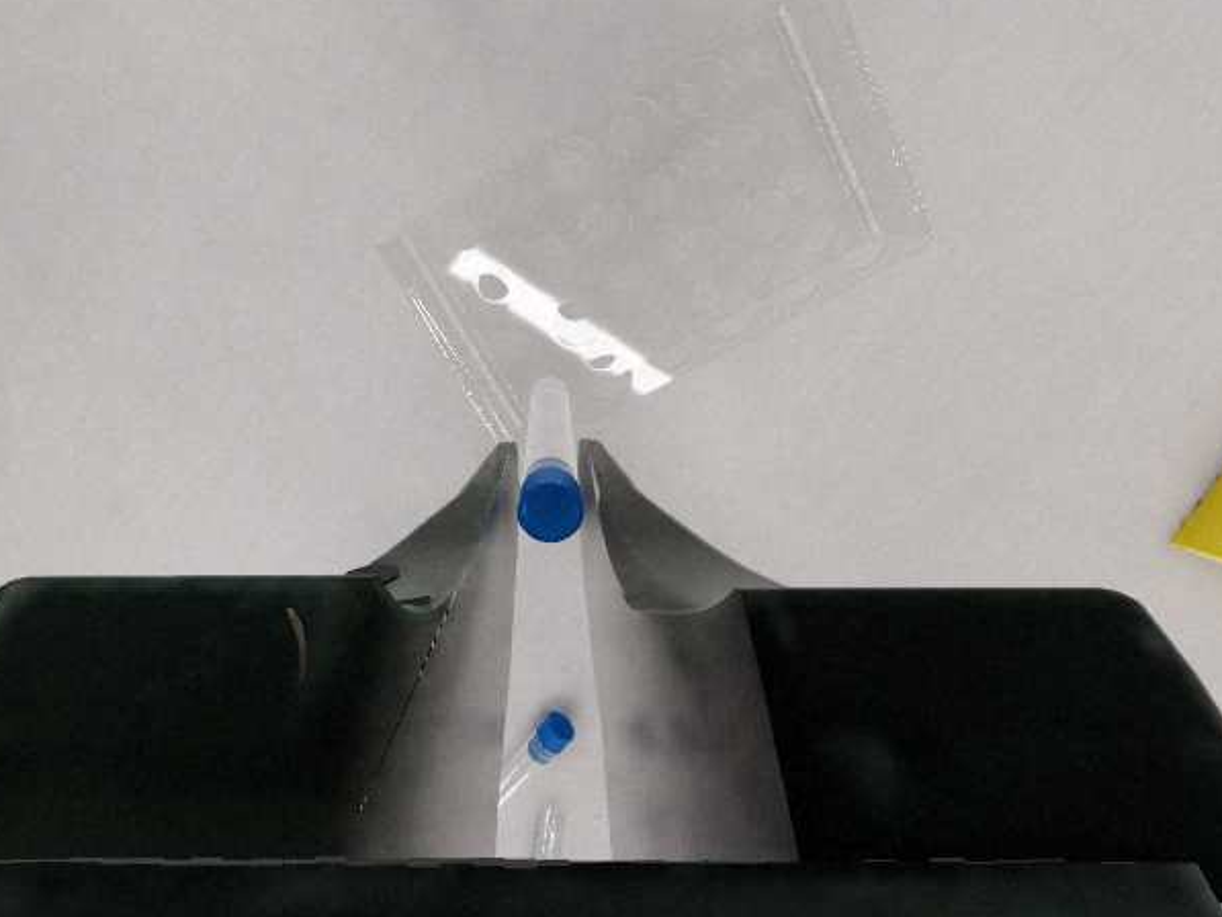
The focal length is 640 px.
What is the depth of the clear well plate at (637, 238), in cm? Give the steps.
True size ≈ 13.2 cm
Edge pixels: (448, 369), (890, 99)
Size in pixels = √((890 − 448)² + (369 − 99)²) = 518 px
Depth = focal length × true size ÷ size in pixels = 640 × 13.2 ÷ 518 = 16.3 cm
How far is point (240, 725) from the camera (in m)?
0.030
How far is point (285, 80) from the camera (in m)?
0.193
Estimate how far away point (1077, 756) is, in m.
0.028
